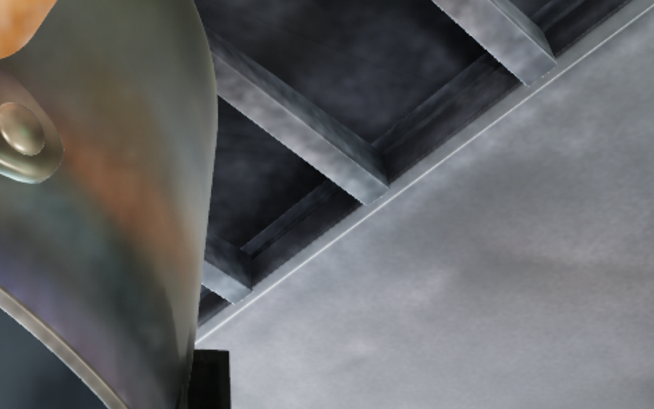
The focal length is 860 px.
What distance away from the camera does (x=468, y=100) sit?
236 millimetres

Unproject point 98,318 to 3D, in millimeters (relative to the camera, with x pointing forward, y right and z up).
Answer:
(105, -29, -14)

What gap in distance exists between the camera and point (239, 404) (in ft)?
1.054

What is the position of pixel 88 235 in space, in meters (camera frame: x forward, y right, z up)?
(0.113, -0.032, -0.004)

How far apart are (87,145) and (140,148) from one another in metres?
0.017

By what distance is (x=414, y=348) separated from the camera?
0.296 metres

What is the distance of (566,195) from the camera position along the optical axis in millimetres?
249

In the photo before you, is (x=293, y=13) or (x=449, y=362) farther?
(x=449, y=362)

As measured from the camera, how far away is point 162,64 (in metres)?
0.160

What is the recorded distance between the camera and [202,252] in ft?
0.566

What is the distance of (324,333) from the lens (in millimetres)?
293

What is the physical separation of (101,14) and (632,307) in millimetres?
201

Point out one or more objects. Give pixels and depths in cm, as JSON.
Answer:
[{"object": "stovetop grate", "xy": [302, 126], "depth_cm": 23.0}]

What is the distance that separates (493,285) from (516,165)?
0.158 ft

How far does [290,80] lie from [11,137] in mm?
183

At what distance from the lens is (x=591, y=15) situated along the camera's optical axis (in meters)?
0.214
